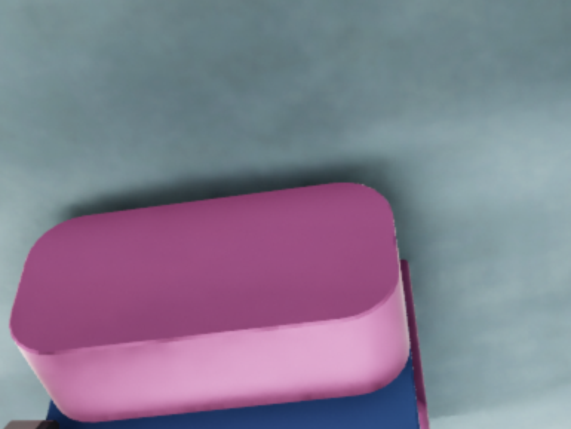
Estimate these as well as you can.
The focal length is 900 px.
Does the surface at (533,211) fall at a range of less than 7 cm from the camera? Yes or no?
no
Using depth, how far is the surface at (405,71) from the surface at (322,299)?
3.5 cm
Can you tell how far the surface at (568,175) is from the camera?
14.6 cm
